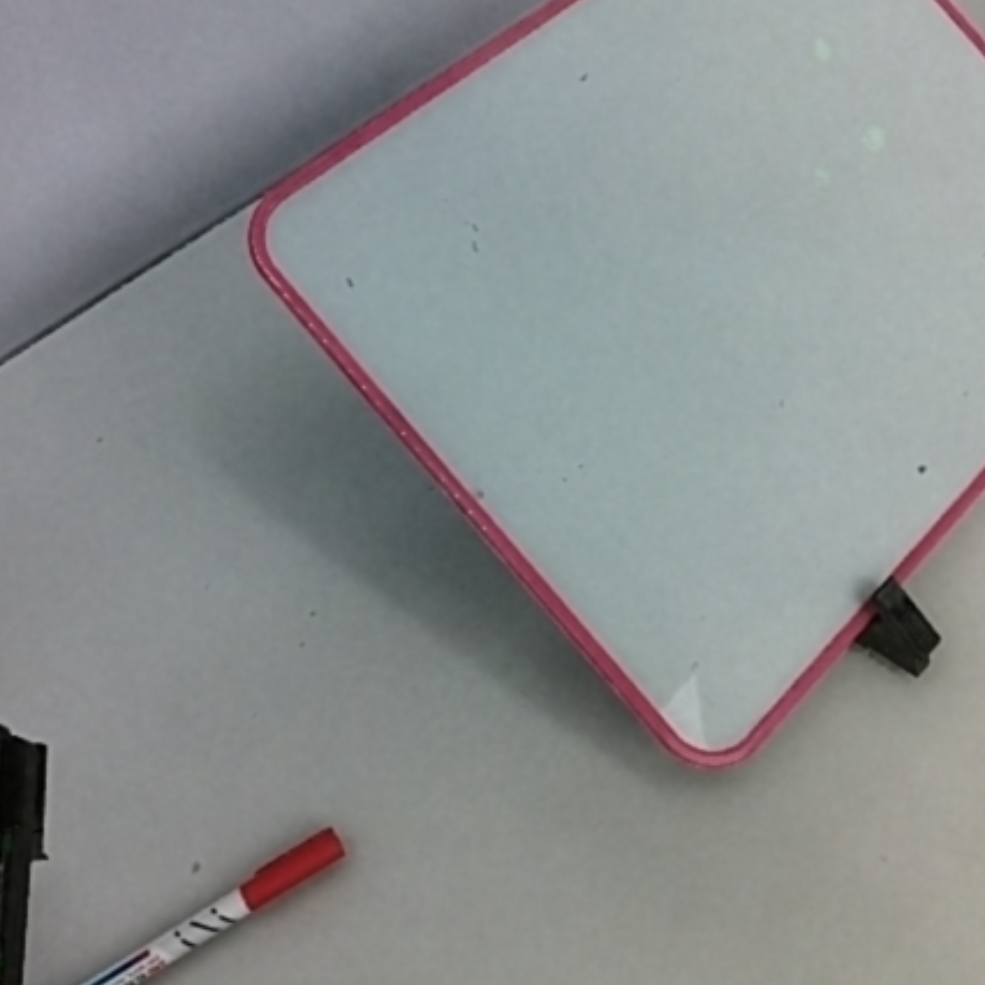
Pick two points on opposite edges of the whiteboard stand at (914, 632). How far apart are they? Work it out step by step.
Physical size ≈ 2.7 cm
Edges: (876, 610), (936, 645)
Size in pixels = √((936 - 876)² + (645 - 610)²) = 69 px
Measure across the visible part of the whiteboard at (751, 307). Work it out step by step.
Physical size ≈ 28.1 cm
Edges: (511, 29), (945, 532)
Size in pixels = √((945 - 511)² + (532 - 29)²) = 664 px
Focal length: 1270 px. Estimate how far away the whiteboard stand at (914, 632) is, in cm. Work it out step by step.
Depth = focal length × physical size / size in pixels = 1270 × 2.7 / 69 = 49.7 cm
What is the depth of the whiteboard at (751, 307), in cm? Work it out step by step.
Depth = focal length × physical size / size in pixels = 1270 × 28.1 / 664 = 53.7 cm
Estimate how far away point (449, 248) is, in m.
0.50
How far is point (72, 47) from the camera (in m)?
0.75
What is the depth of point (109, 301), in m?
0.79
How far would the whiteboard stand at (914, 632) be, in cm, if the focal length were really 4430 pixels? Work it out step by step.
Depth = focal length × physical size / size in pixels = 4430 × 2.7 / 69 = 173.3 cm
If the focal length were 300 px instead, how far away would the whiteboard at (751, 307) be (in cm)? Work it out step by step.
Depth = focal length × physical size / size in pixels = 300 × 28.1 / 664 = 12.7 cm
